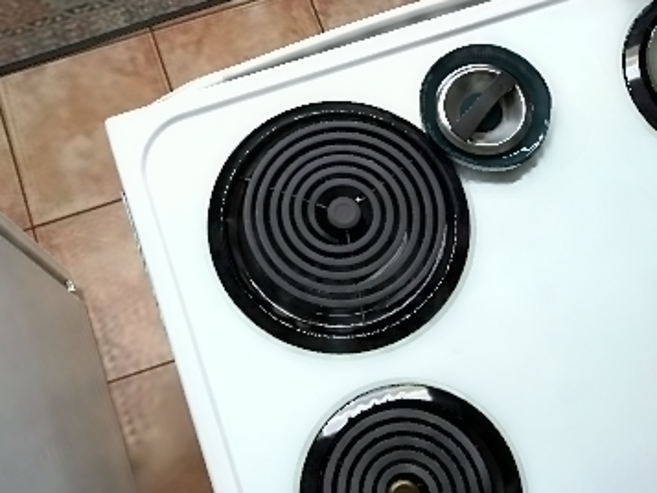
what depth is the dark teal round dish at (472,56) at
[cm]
84.3
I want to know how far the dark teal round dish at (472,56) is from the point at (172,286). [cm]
36.9
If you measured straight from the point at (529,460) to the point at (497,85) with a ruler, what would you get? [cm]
34.6
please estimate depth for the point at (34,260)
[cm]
136.3
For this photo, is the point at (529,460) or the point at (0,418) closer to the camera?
point at (529,460)
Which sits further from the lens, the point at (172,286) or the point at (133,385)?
point at (133,385)
